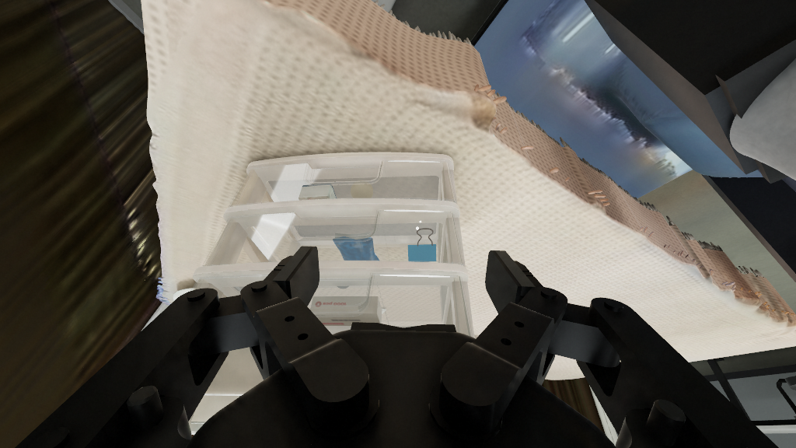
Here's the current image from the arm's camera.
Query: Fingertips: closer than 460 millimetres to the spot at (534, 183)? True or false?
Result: true
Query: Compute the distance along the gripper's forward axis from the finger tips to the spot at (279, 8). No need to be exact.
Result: ~4 inches
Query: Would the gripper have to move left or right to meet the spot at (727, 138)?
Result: right
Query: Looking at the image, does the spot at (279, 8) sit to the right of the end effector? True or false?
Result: false
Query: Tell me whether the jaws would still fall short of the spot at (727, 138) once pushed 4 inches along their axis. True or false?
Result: true
